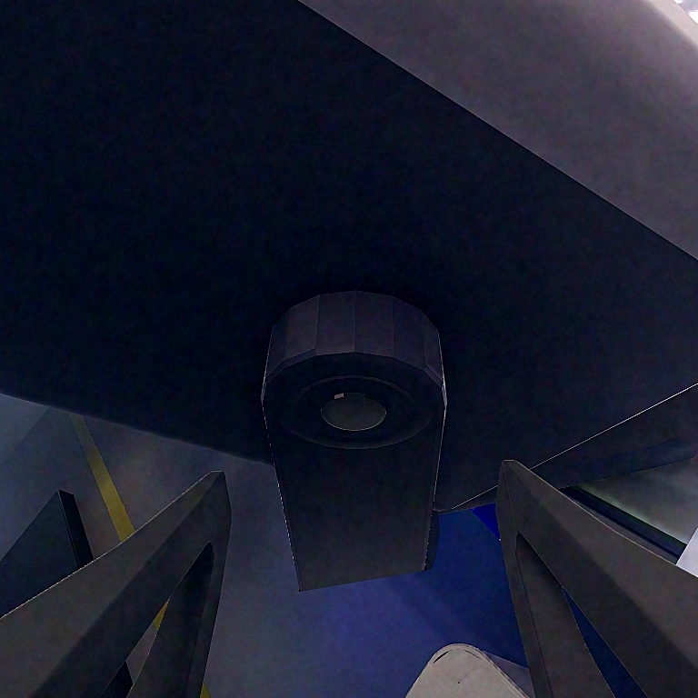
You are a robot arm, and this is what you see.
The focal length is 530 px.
distance camera pixel 582,557
Give it in cm. Roughly is fine.
Answer:
7
Which lies at a shorter distance from the camera: pixel 647,272 or pixel 480,441?
Answer:
pixel 647,272
Estimate depth: pixel 55,173. Give it in cm. Roughly is fine.
Answer:
7
Checking: how far is pixel 281,518 from my camera right now, in cm? Roughly is fine.
Answer:
120
